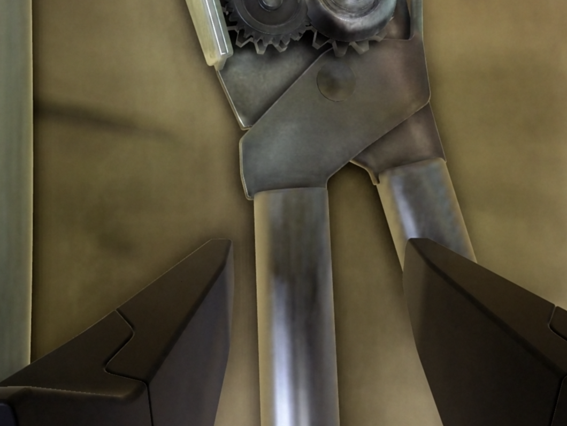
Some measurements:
<question>Give the depth of point 29,357 relative to the camera.</question>
<answer>9.8 cm.</answer>
<question>Point 520,271 is how far from the camera?</question>
<answer>15.6 cm.</answer>
<question>distance from camera to the metal can opener at pixel 310,84?</question>
<answer>12.3 cm.</answer>
<question>From this vantage point, how far off is point 259,337?</question>
<answer>11.6 cm.</answer>
<question>the depth at point 161,294?</question>
<answer>8.0 cm.</answer>
<question>What's the depth of point 290,358 in this frame?</question>
<answer>11.1 cm.</answer>
